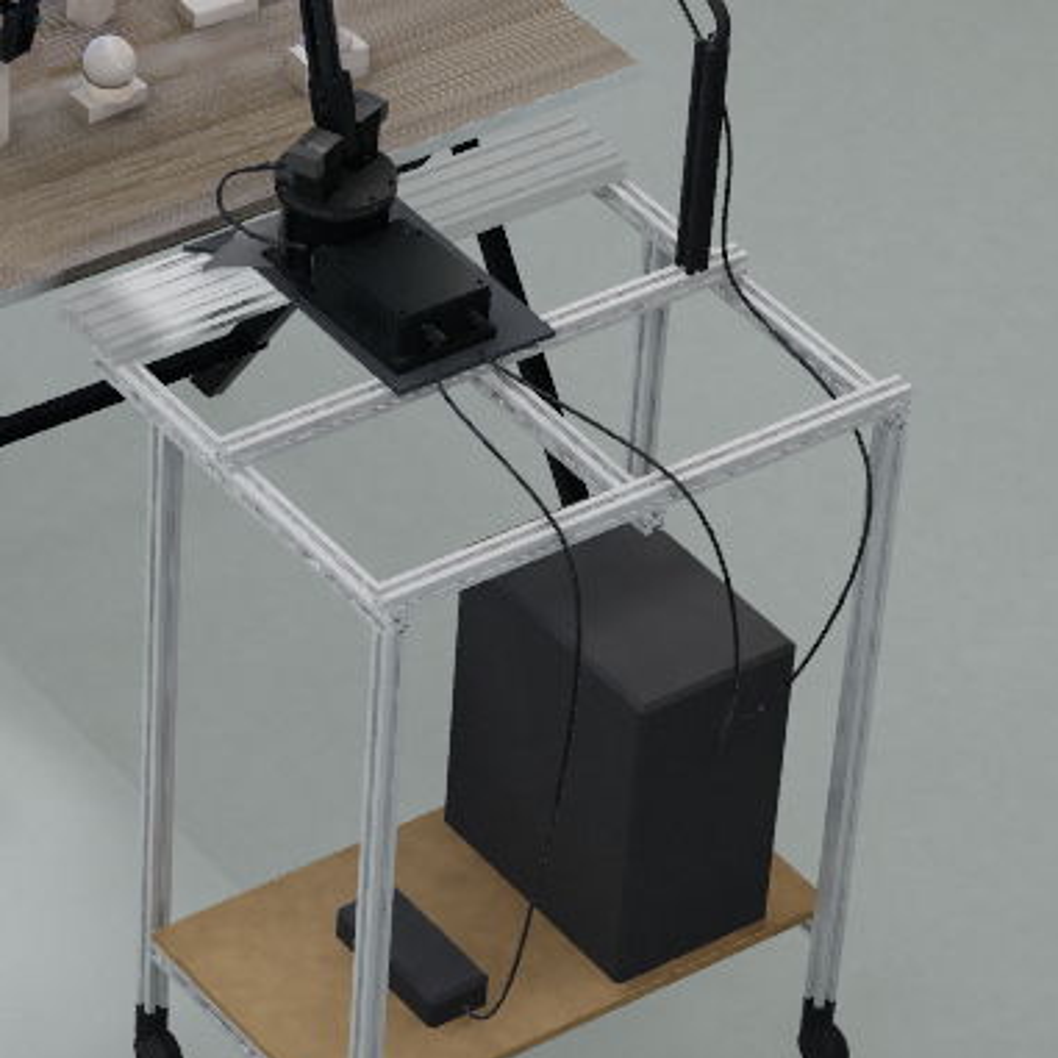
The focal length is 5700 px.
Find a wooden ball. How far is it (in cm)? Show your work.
Location: (118, 56)
Edge pixels: (83, 61), (136, 61)
Size in pixels = 136 - 83 = 53 px
Real size: about 4.3 cm
Depth = focal length * real size / size in pixels = 5700 * 4.3 / 53 = 462.5 cm
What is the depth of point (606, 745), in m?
4.58
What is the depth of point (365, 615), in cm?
423.2
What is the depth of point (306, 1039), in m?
4.62
